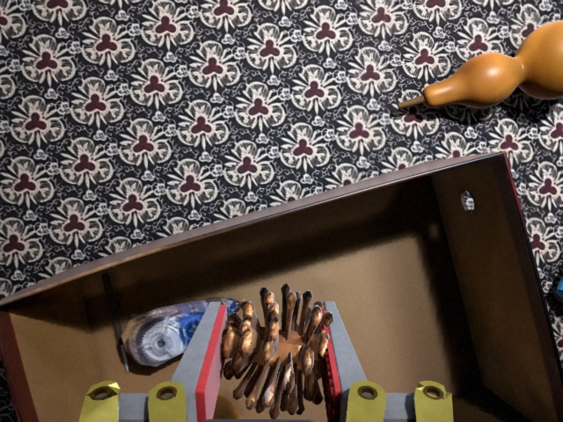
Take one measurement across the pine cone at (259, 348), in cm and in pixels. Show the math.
Actual span ≈ 4.0 cm
Endpoints: (222, 343), (324, 357)
Span in the image = √((324 - 222)² + (357 - 343)²) = 103 px
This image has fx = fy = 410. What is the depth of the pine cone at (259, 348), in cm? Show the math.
Depth = focal length × actual span / span in the image = 410 × 4.0 / 103 = 15.9 cm
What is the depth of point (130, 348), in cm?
31.2
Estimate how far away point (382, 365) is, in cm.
35.1
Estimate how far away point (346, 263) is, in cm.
34.6
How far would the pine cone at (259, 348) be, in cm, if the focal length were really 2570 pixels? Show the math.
Depth = focal length × actual span / span in the image = 2570 × 4.0 / 103 = 99.8 cm
